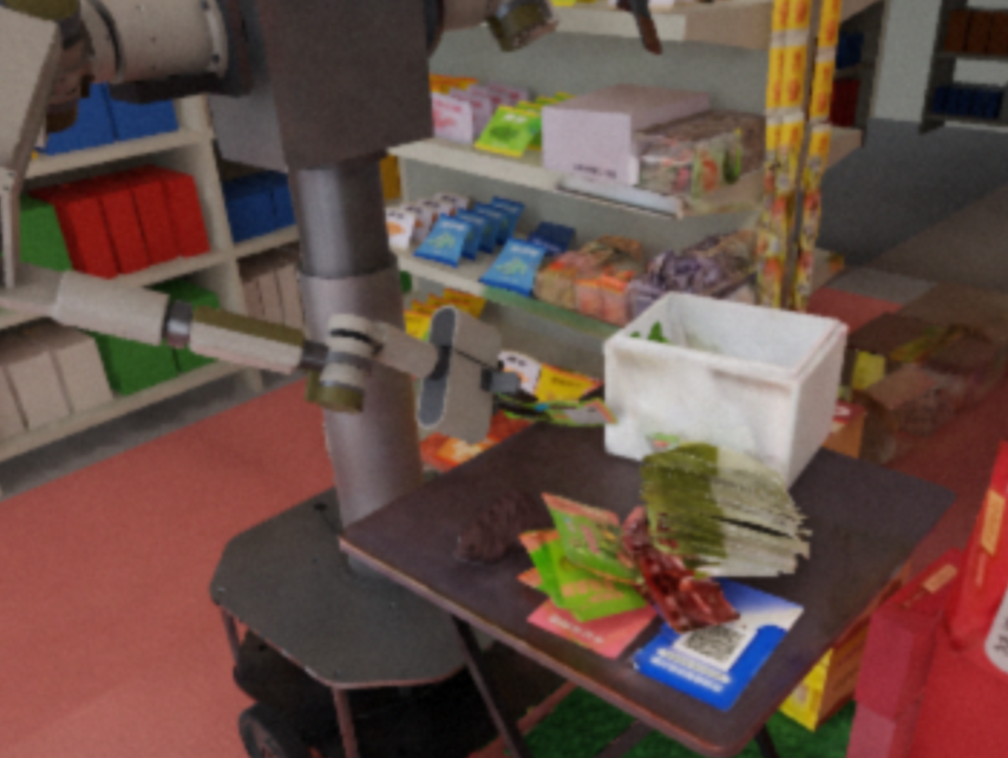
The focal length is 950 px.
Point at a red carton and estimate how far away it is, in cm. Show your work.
Location: (891, 670)
Edge pixels: (880, 714), (922, 571)
Span in pixels = √((922 - 880)² + (714 - 571)²) = 149 px
Physical span ≈ 25.8 cm
Depth = focal length × physical span / span in pixels = 950 × 25.8 / 149 = 164.5 cm
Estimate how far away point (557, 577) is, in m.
1.087
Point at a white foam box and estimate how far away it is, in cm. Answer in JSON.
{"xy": [721, 384], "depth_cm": 124.3}
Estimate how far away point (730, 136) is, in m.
1.668
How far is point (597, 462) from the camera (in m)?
1.378
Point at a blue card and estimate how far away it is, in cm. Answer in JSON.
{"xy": [666, 655], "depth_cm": 102.3}
